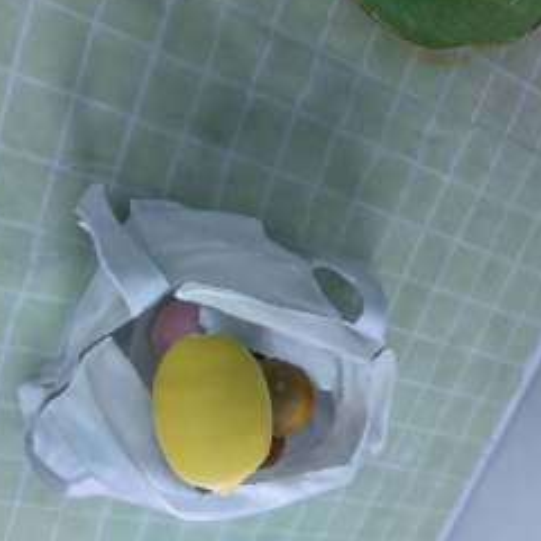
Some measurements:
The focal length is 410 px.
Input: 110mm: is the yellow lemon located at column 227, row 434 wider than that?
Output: no
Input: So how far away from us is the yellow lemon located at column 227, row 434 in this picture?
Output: Its depth is about 191mm.
